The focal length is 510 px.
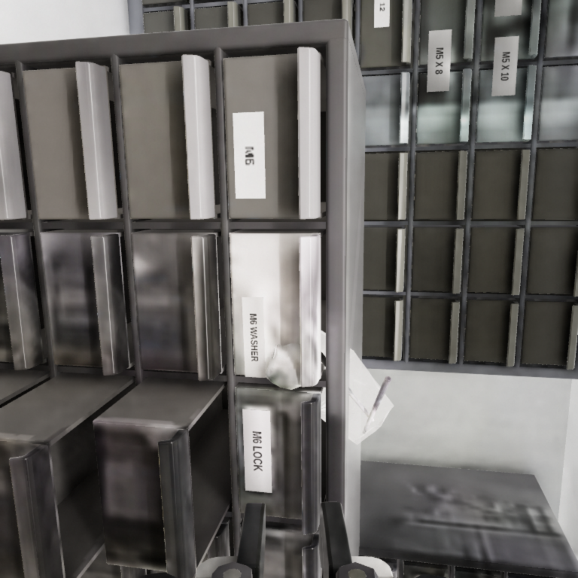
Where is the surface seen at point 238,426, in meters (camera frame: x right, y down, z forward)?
(-0.023, 0.064, 0.240)

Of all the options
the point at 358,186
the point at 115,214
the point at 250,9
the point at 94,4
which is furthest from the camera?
the point at 250,9

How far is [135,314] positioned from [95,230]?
0.148 ft

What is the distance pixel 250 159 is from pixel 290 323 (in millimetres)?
72

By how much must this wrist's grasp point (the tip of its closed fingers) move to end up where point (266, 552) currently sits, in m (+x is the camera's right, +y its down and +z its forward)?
(-0.013, 0.041, 0.062)

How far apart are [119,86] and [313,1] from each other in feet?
0.81

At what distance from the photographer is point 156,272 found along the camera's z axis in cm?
23.2

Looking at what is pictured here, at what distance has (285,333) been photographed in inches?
8.93

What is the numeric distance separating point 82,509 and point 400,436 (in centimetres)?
45.9

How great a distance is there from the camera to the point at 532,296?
0.42m

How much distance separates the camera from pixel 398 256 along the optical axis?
417mm

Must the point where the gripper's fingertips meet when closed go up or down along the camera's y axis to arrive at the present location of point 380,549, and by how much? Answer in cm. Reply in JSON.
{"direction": "down", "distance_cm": 15.4}

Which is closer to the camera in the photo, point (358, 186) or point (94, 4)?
point (358, 186)

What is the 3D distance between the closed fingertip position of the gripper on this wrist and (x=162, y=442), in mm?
58

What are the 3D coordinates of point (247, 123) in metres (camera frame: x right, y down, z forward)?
(-0.017, -0.068, 0.211)

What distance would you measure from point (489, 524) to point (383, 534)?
0.11m

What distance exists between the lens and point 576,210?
1.298 ft

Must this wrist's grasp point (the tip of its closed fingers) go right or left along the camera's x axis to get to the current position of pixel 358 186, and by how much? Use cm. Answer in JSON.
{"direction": "right", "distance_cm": 3.8}

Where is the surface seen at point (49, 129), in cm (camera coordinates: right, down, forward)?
(-10.7, -7.1, 22.8)

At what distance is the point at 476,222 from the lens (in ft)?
1.36

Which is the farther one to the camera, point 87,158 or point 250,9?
point 250,9

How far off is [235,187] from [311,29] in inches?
2.69

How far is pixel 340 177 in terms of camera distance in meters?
0.21

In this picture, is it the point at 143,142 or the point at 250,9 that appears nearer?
the point at 143,142

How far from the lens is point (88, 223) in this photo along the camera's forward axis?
23.7 cm

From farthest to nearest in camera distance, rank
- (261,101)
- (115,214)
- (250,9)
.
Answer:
1. (250,9)
2. (115,214)
3. (261,101)

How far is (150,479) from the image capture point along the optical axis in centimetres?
20.4
